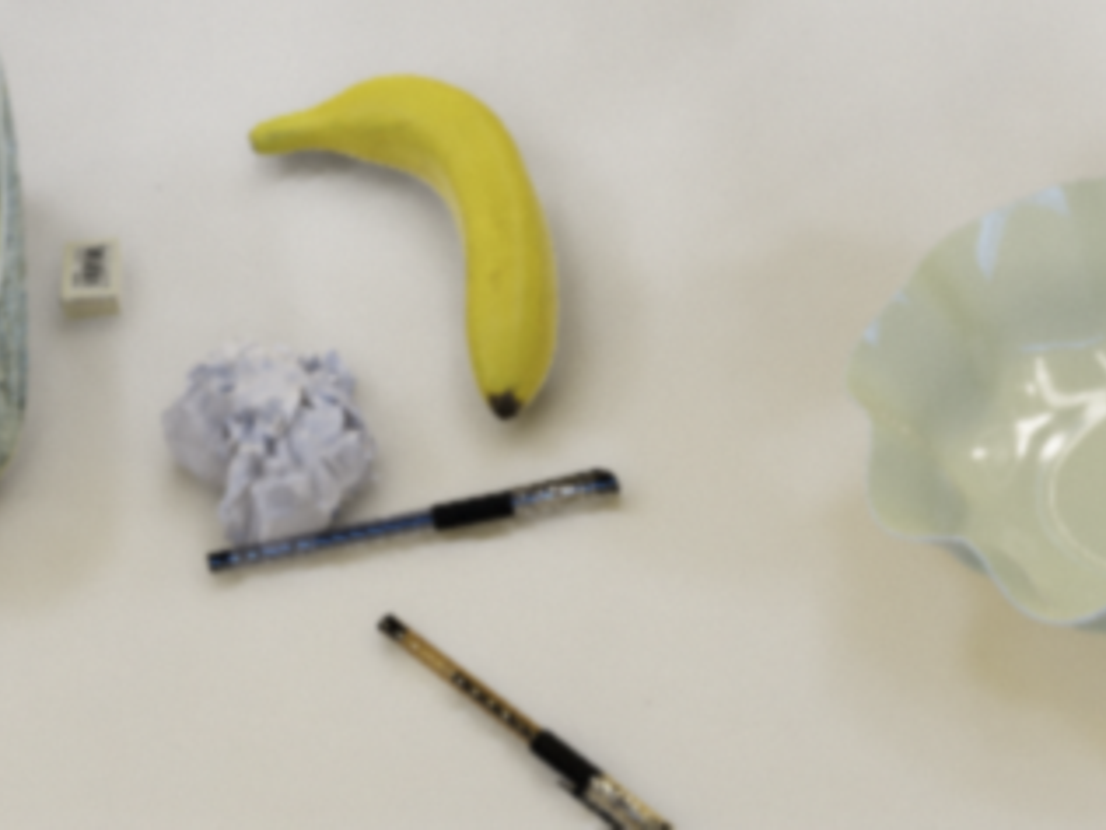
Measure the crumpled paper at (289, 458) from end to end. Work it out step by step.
True size ≈ 7.9 cm
Edges: (220, 343), (328, 521)
Apparent size = sqrt((328 - 220)^2 + (521 - 343)^2) = 208 px
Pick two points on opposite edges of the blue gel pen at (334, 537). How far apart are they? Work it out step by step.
True size ≈ 11.3 cm
Edges: (208, 563), (514, 502)
Apparent size = sqrt((514 - 208)^2 + (563 - 502)^2) = 312 px
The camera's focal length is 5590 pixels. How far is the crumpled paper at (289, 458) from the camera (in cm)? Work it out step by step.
Distance from the camera = focal length * true size / apparent size = 5590 * 7.9 / 208 = 212.3 cm
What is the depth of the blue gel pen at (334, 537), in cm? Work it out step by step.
Distance from the camera = focal length * true size / apparent size = 5590 * 11.3 / 312 = 202.5 cm
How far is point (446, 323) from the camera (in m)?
2.10
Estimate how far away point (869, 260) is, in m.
2.09
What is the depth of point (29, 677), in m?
2.01
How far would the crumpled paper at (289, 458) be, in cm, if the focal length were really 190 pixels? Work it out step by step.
Distance from the camera = focal length * true size / apparent size = 190 * 7.9 / 208 = 7.2 cm
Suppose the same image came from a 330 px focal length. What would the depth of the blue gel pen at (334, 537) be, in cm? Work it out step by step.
Distance from the camera = focal length * true size / apparent size = 330 * 11.3 / 312 = 12.0 cm
